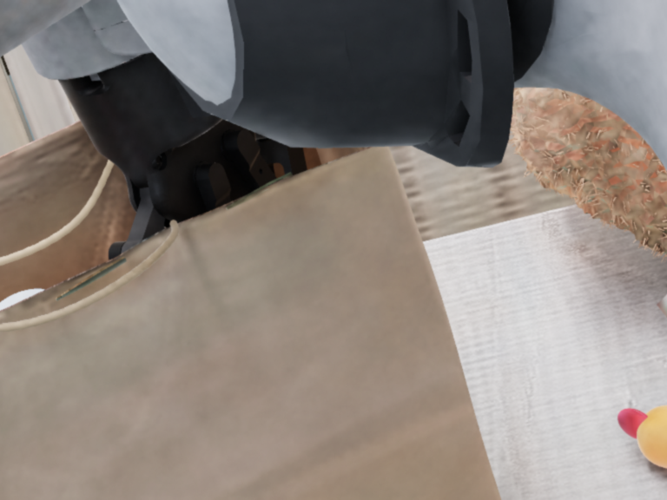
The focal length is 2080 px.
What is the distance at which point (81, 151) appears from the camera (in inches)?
38.87

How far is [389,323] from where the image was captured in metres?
0.946

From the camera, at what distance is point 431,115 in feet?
1.236

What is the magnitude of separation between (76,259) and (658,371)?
1.161 feet

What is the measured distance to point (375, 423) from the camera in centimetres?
96.7

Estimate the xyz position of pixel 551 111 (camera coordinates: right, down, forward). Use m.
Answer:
(0.121, -0.077, 1.162)

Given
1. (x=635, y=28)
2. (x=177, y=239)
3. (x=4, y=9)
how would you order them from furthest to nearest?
1. (x=177, y=239)
2. (x=4, y=9)
3. (x=635, y=28)

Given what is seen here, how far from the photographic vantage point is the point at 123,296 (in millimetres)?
889

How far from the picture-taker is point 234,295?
914 millimetres

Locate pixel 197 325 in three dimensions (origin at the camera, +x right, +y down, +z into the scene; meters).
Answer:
(-0.060, 0.033, 0.912)

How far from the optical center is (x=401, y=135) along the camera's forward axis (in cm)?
38.6

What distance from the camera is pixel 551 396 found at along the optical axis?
3.855ft

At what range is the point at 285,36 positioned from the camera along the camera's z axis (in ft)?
1.203

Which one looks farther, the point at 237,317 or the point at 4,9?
the point at 237,317

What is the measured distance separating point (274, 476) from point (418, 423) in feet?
0.240

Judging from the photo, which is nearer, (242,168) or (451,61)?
(451,61)

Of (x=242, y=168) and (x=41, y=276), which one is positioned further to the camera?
(x=41, y=276)

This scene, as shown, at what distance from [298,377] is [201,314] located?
5.9 cm

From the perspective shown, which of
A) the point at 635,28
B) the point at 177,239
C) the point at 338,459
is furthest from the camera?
the point at 338,459

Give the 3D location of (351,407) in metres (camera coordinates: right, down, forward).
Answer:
(0.008, 0.073, 0.957)

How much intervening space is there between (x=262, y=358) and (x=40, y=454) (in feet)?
0.354

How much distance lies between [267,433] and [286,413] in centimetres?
1.2

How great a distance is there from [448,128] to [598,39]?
34mm
